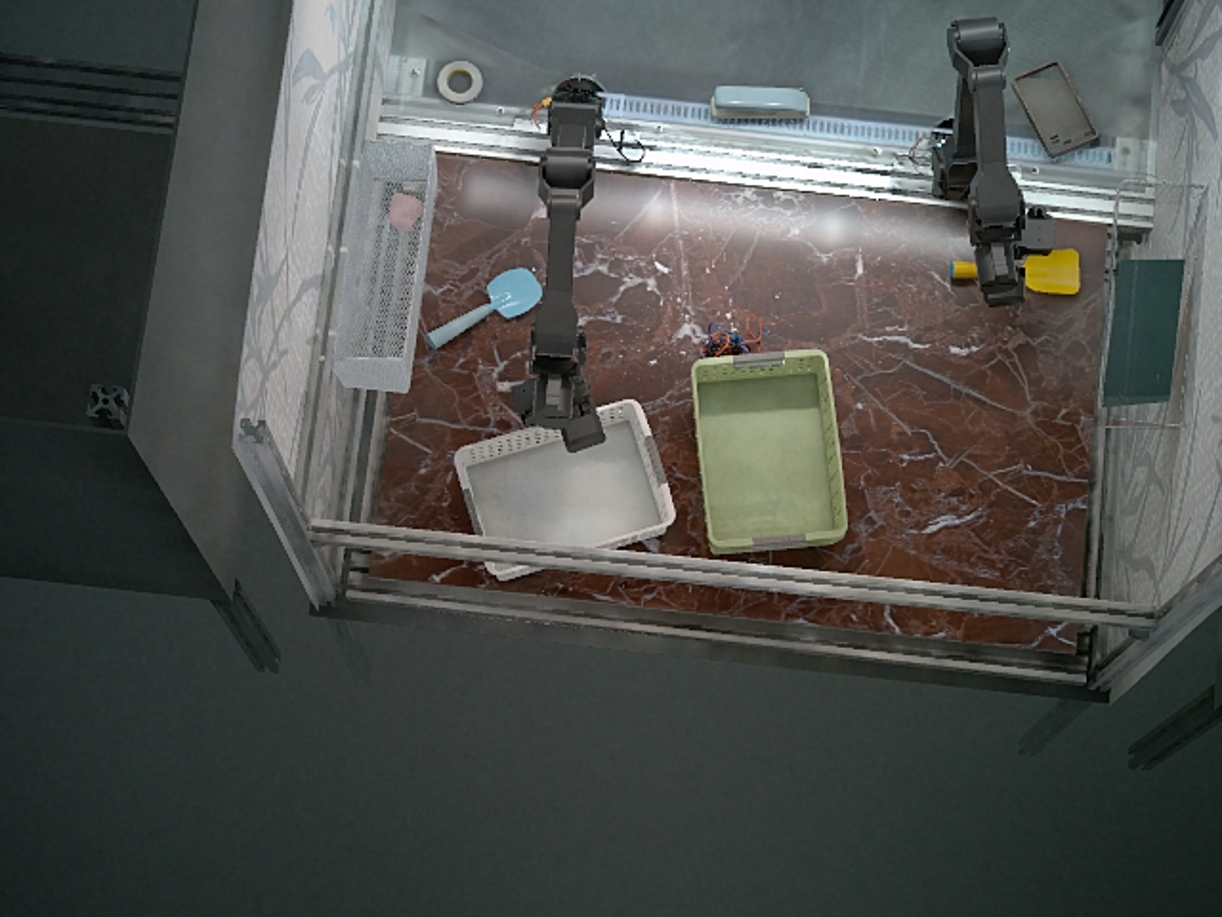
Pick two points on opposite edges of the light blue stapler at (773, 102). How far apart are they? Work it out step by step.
True size: about 16.0 cm
Opposite edges: (710, 102), (809, 102)
Size in the image = 809 - 710 = 99 px
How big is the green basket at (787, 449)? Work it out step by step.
True size: about 29.8 cm
Opposite edges: (759, 353), (779, 544)
Size in the image = sqrt((779 - 759)^2 + (544 - 353)^2) = 192 px
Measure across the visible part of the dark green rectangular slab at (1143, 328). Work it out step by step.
True size: about 21.7 cm
Opposite edges: (1135, 404), (1151, 260)
Size in the image = sqrt((1151 - 1135)^2 + (404 - 260)^2) = 145 px
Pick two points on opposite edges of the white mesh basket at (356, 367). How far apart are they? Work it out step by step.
True size: about 36.6 cm
Opposite edges: (369, 389), (403, 141)
Size in the image = sqrt((403 - 369)^2 + (389 - 141)^2) = 250 px
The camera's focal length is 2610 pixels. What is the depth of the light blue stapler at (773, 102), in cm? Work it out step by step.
Depth = focal length * true size / size in the image = 2610 * 16.0 / 99 = 421.8 cm
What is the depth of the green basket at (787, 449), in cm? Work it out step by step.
Depth = focal length * true size / size in the image = 2610 * 29.8 / 192 = 405.1 cm
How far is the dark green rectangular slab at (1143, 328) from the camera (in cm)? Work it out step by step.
Depth = focal length * true size / size in the image = 2610 * 21.7 / 145 = 390.6 cm
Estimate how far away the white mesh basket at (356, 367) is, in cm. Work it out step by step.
Depth = focal length * true size / size in the image = 2610 * 36.6 / 250 = 382.1 cm
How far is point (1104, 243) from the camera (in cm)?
414.5
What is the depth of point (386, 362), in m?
3.72
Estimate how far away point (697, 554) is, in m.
4.01
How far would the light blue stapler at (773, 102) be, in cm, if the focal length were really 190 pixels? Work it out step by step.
Depth = focal length * true size / size in the image = 190 * 16.0 / 99 = 30.7 cm
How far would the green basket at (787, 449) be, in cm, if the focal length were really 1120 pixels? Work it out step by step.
Depth = focal length * true size / size in the image = 1120 * 29.8 / 192 = 173.8 cm
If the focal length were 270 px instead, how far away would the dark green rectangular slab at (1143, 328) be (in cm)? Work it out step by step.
Depth = focal length * true size / size in the image = 270 * 21.7 / 145 = 40.4 cm
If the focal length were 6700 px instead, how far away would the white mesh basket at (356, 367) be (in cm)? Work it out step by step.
Depth = focal length * true size / size in the image = 6700 * 36.6 / 250 = 980.9 cm
